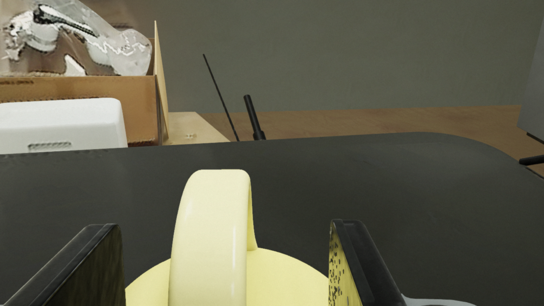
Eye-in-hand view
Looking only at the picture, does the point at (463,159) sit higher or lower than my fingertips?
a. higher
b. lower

a

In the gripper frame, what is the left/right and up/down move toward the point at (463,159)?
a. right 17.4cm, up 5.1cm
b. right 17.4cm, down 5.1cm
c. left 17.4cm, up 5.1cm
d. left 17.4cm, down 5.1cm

b

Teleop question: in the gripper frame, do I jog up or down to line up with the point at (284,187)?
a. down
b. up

a

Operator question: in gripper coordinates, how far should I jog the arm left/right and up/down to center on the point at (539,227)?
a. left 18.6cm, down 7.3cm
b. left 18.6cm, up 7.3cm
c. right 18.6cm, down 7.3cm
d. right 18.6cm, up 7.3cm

c

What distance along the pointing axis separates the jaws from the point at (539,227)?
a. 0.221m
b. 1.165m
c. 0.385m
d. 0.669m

a

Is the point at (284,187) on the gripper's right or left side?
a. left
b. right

b

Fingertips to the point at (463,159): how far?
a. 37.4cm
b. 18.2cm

a

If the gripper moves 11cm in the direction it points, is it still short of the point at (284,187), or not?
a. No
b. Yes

b

